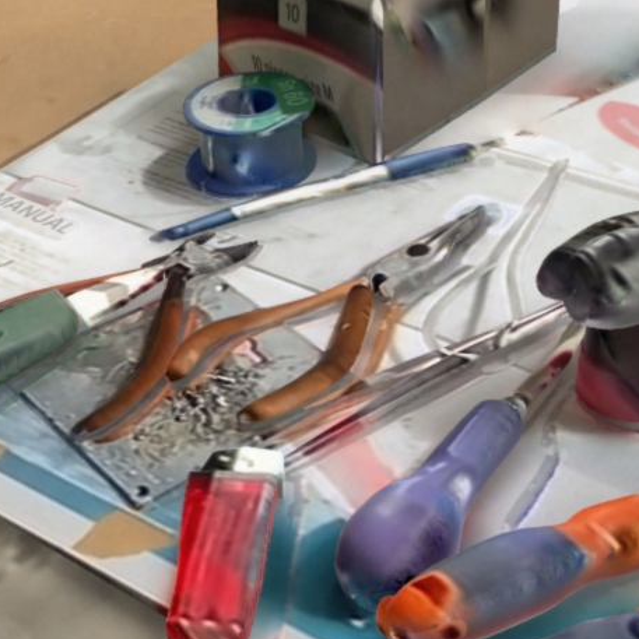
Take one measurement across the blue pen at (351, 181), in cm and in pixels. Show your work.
Physical size ≈ 13.6 cm
Opposite edges: (153, 234), (477, 148)
Apparent size = √((477 − 153)² + (234 − 148)²) = 335 px
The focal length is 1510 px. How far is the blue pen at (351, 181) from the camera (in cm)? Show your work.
Depth = focal length × physical size / apparent size = 1510 × 13.6 / 335 = 61.3 cm
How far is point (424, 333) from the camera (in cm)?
53.2
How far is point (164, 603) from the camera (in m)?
0.449
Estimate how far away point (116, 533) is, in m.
0.475
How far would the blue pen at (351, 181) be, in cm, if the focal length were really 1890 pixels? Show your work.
Depth = focal length × physical size / apparent size = 1890 × 13.6 / 335 = 76.7 cm
